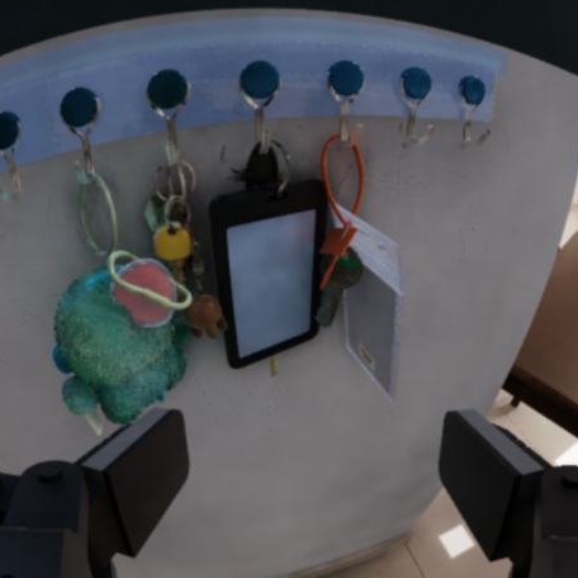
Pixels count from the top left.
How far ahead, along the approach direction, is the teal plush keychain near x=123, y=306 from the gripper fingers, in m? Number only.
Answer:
0.053
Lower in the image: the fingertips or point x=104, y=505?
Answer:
point x=104, y=505
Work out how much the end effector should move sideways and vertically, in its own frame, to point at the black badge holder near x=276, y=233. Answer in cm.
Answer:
left by 2.1 and up by 6.7
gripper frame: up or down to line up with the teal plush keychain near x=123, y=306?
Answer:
up
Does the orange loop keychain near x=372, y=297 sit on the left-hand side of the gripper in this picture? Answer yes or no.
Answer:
no
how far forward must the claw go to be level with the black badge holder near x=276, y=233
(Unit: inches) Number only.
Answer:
3.8
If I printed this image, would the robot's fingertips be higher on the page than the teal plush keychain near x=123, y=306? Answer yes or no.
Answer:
no
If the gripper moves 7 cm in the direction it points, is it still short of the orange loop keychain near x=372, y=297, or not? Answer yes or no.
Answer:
yes
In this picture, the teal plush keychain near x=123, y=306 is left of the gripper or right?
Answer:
left
